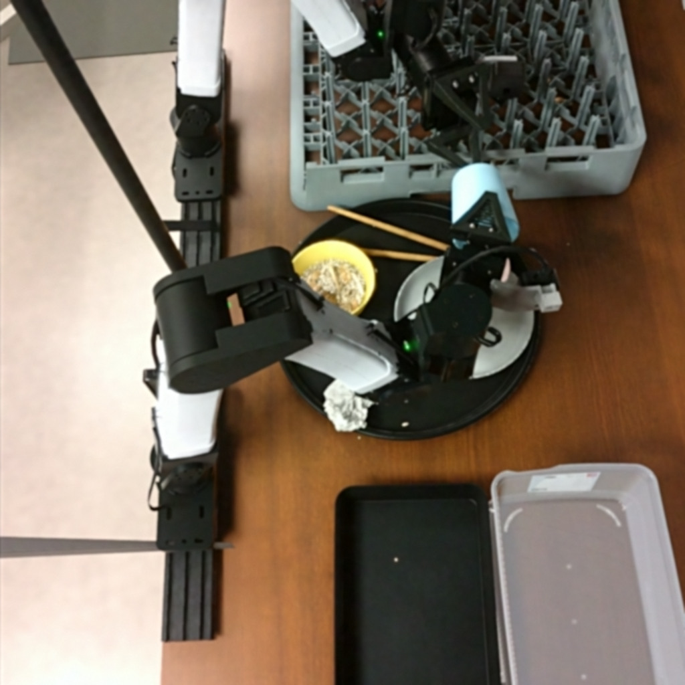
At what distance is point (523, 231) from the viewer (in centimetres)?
120.0

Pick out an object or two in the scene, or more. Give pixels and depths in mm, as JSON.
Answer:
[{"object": "yellow bowl", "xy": [302, 264], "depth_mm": 1161}, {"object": "grey dishwasher rack", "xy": [612, 175], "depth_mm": 1175}, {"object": "clear plastic bin", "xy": [591, 597], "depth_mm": 985}, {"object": "wooden chopstick", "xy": [440, 245], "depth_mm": 1178}]

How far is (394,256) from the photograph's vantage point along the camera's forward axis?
46.62 inches

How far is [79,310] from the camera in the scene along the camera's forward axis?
6.677 feet

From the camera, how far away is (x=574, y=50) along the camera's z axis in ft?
4.116

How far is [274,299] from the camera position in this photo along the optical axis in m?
0.722

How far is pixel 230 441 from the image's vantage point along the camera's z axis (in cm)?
110.0

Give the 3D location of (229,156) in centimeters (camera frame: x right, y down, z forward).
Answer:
(-17.4, -28.6, 128.5)

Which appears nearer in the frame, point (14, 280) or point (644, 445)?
point (644, 445)

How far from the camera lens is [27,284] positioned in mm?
2074

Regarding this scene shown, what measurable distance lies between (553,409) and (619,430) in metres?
0.086

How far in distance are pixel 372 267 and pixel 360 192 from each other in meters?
0.111

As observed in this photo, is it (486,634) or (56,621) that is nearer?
(486,634)

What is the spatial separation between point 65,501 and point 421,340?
4.145ft

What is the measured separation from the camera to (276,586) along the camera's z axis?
40.19 inches

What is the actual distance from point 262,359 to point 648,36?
0.977 m

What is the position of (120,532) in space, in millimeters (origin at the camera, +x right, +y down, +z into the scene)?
(-479, 410, 1809)

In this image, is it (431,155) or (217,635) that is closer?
(217,635)
